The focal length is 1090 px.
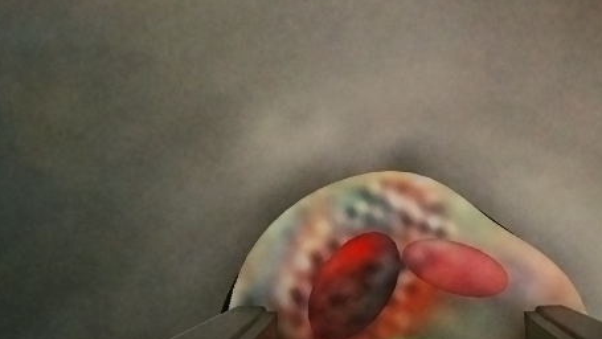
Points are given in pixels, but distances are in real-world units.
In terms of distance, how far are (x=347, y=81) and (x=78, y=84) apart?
0.030 metres

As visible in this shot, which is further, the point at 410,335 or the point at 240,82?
the point at 240,82

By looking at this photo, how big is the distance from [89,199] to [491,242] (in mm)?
45

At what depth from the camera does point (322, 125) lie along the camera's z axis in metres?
0.126

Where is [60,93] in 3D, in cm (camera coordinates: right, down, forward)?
(-2.5, -0.8, 11.4)

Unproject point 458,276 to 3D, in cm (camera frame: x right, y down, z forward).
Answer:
(1.4, 1.0, 10.0)

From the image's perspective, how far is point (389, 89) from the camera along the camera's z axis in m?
0.125

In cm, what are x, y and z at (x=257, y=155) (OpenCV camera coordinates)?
(-0.5, -0.2, 12.6)

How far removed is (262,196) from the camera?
127 mm

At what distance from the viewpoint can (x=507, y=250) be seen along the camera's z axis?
0.331 feet

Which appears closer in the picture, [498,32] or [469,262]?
[469,262]

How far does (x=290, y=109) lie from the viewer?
0.125 meters

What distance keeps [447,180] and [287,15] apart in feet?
0.089

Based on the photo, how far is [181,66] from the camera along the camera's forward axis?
11.9 centimetres

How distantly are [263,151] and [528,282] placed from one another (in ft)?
0.126

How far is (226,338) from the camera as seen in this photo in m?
0.081

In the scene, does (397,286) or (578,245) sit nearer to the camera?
(397,286)

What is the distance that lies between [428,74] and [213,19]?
25mm

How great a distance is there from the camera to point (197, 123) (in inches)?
4.83

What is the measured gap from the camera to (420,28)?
122 millimetres
